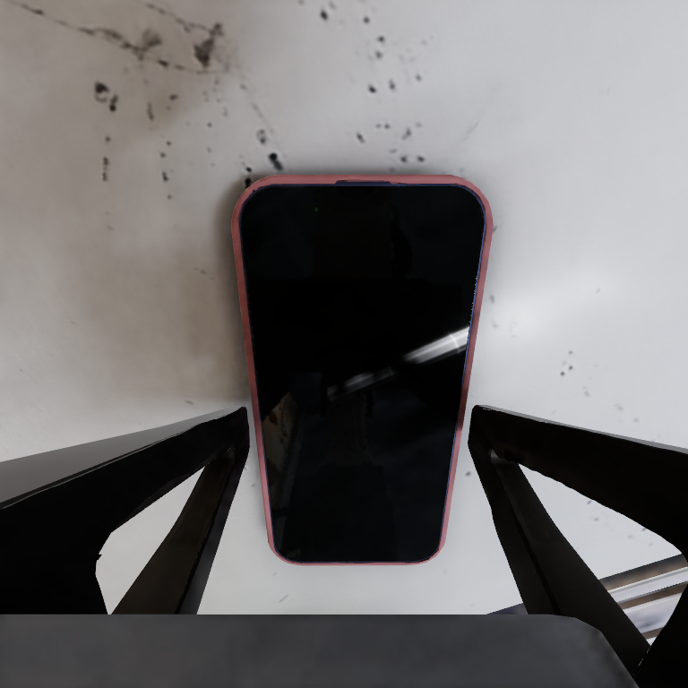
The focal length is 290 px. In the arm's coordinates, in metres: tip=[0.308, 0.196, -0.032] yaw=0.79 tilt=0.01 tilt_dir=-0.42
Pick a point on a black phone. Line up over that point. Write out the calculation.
Black phone: pixel (377, 488)
Where the gripper would land: (358, 415)
Error right in the image ≈ 0.007 m
Error up in the image ≈ -0.033 m
Image right, in the arm's axes = (cos(yaw), sin(yaw)) = (cos(0.79), sin(0.79)) = (0.704, 0.710)
Image up, in the arm's axes = (-sin(yaw), cos(yaw)) = (-0.710, 0.704)
Move = error right × image right + error up × image up = 0.007 × (0.704, 0.710) + (-0.033) × (-0.710, 0.704) = (0.028, -0.018) m
Target = tip + move = (0.308, 0.196) + (0.028, -0.018) = (0.336, 0.178) m
Length of the move = √(0.028² + (-0.018)²) = 0.033 m
Lined up before the move (within 0.02 m)? 0.033 ≥ 0.02, so no
